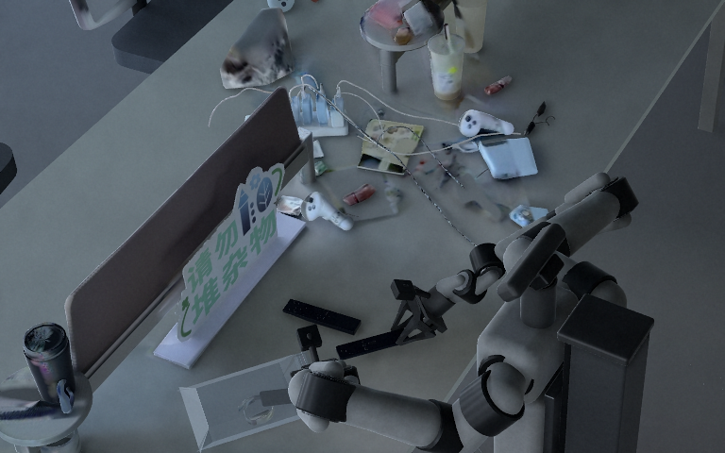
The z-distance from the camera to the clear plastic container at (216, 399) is 2.92 meters.
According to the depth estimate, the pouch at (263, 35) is 3.87 meters from the camera.
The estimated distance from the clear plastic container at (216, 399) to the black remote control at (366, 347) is 0.33 meters.
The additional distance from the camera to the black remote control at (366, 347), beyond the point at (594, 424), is 0.51 meters.
